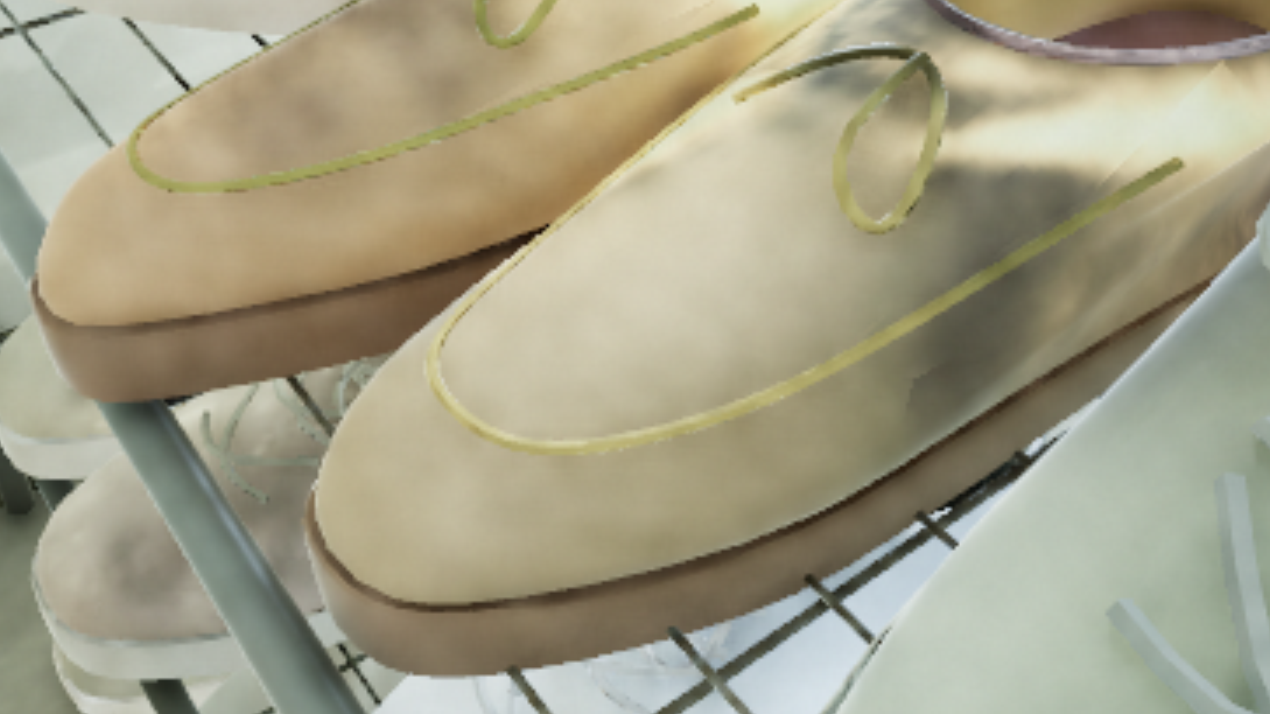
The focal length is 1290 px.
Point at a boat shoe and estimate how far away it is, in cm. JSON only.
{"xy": [614, 411], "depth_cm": 21.3}
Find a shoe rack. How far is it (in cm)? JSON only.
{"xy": [267, 635], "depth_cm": 22.8}
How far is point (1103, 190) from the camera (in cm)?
23.3
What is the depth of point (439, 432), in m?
0.214
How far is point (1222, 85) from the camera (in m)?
0.237
